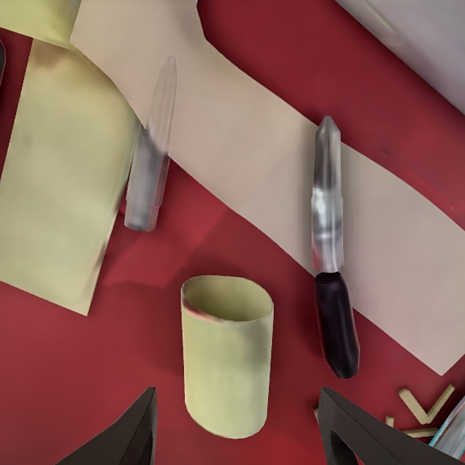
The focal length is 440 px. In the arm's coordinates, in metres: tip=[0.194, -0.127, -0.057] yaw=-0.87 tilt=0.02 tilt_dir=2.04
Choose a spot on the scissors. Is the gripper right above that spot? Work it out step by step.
Scissors: pixel (456, 437)
Going straight down, the gripper lands at: (235, 376)
Gap right in the picture ≈ 0.107 m
Gap up in the picture ≈ -0.052 m
Picture right, in the arm's axes = (cos(yaw), sin(yaw)) = (cos(-0.87), sin(-0.87)) = (0.645, -0.764)
Picture up, in the arm's axes = (-sin(yaw), cos(yaw)) = (0.764, 0.645)
Move = gap right × picture right + gap up × picture up = 0.107 × (0.645, -0.764) + (-0.052) × (0.764, 0.645) = (0.029, -0.115) m
New position = tip + move = (0.194, -0.127) + (0.029, -0.115) = (0.223, -0.242) m
Distance to move = √(0.029² + (-0.115)²) = 0.119 m
Lined up (within 0.02 m)? 0.119 ≥ 0.02, so no
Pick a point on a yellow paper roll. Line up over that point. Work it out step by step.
Yellow paper roll: pixel (228, 396)
Going straight down, the gripper lands at: (235, 376)
Gap right in the picture ≈ -0.002 m
Gap up in the picture ≈ -0.010 m
Picture right, in the arm's axes = (cos(yaw), sin(yaw)) = (cos(-0.87), sin(-0.87)) = (0.645, -0.764)
Picture up, in the arm's axes = (-sin(yaw), cos(yaw)) = (0.764, 0.645)
Move = gap right × picture right + gap up × picture up = -0.002 × (0.645, -0.764) + (-0.010) × (0.764, 0.645) = (-0.009, -0.005) m
New position = tip + move = (0.194, -0.127) + (-0.009, -0.005) = (0.185, -0.132) m
Distance to move = √((-0.009)² + (-0.005)²) = 0.010 m
Lined up already (within 0.02 m)? 0.010 < 0.02, so yes
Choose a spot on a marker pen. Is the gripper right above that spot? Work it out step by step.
Marker pen: pixel (159, 136)
Going straight down, the gripper lands at: (235, 376)
Gap right in the picture ≈ -0.029 m
Gap up in the picture ≈ 0.088 m
Picture right, in the arm's axes = (cos(yaw), sin(yaw)) = (cos(-0.87), sin(-0.87)) = (0.645, -0.764)
Picture up, in the arm's axes = (-sin(yaw), cos(yaw)) = (0.764, 0.645)
Move = gap right × picture right + gap up × picture up = -0.029 × (0.645, -0.764) + 0.088 × (0.764, 0.645) = (0.049, 0.079) m
New position = tip + move = (0.194, -0.127) + (0.049, 0.079) = (0.243, -0.048) m
Distance to move = √(0.049² + 0.079²) = 0.093 m
Lined up (within 0.02 m)? 0.093 ≥ 0.02, so no
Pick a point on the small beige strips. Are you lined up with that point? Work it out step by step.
Small beige strips: pixel (417, 413)
Going straight down, the gripper lands at: (235, 376)
Gap right in the picture ≈ 0.089 m
Gap up in the picture ≈ -0.043 m
Picture right, in the arm's axes = (cos(yaw), sin(yaw)) = (cos(-0.87), sin(-0.87)) = (0.645, -0.764)
Picture up, in the arm's axes = (-sin(yaw), cos(yaw)) = (0.764, 0.645)
Move = gap right × picture right + gap up × picture up = 0.089 × (0.645, -0.764) + (-0.043) × (0.764, 0.645) = (0.025, -0.096) m
New position = tip + move = (0.194, -0.127) + (0.025, -0.096) = (0.219, -0.223) m
Distance to move = √(0.025² + (-0.096)²) = 0.099 m
Lined up (within 0.02 m)? 0.099 ≥ 0.02, so no
